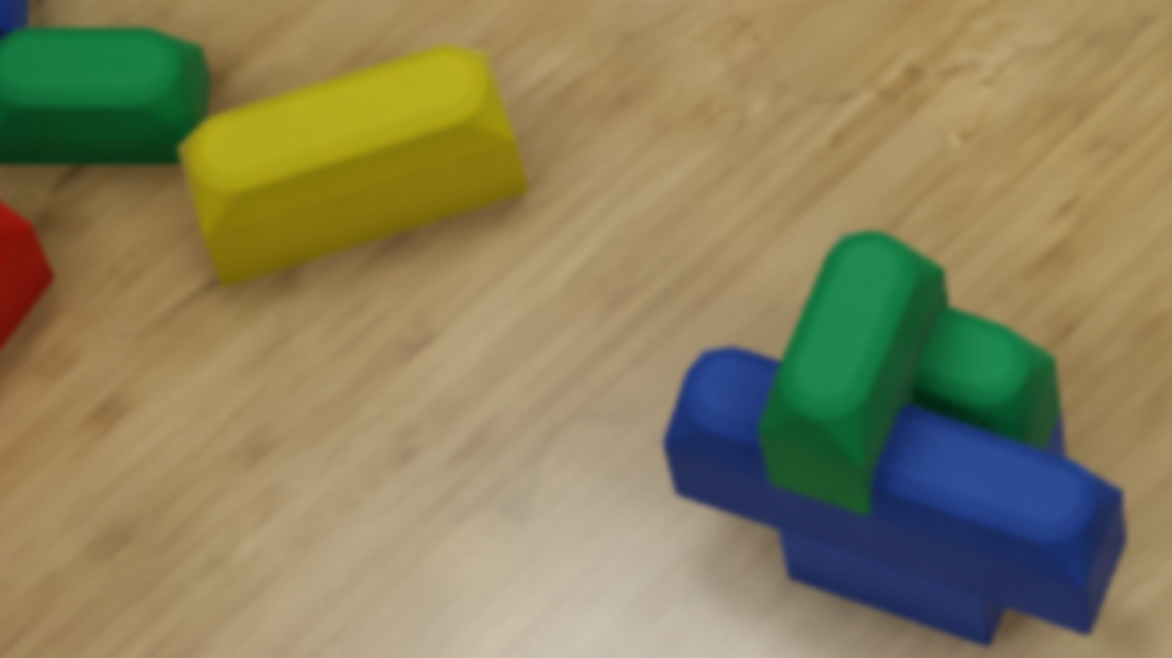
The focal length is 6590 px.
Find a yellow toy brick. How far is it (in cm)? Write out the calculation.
Position in the image: (418, 113)
Edge pixels: (196, 208), (506, 111)
Size in pixels = sqrt((506 - 196)**2 + (208 - 111)**2) = 325 px
Physical size ~ 9.6 cm
Distance from the camera = focal length * physical size / size in pixels = 6590 * 9.6 / 325 = 194.7 cm
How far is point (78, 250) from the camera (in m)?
1.992
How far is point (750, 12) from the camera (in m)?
2.025
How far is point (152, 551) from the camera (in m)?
1.945
